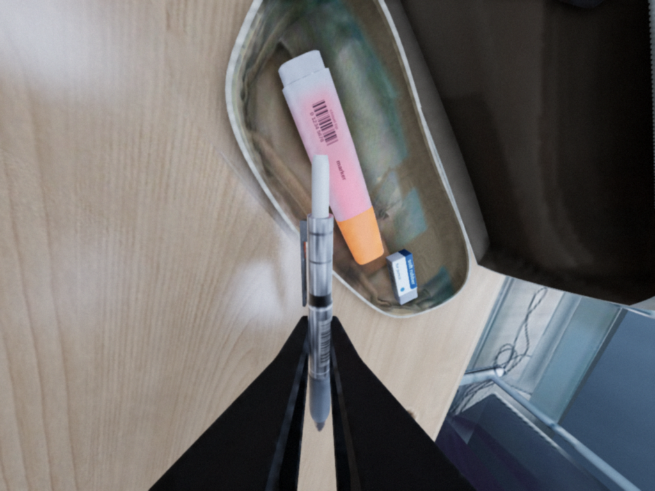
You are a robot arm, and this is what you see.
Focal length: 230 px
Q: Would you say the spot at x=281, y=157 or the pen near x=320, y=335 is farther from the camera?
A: The farther one is the spot at x=281, y=157.
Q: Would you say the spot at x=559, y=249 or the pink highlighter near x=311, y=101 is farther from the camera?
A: The farther one is the spot at x=559, y=249.
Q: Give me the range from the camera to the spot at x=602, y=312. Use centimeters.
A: Close to 115.9 cm.
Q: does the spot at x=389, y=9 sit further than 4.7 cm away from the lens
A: Yes
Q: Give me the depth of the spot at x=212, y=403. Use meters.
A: Depth: 0.173 m.
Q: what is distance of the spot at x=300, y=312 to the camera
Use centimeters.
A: It's roughly 17.7 cm from the lens.
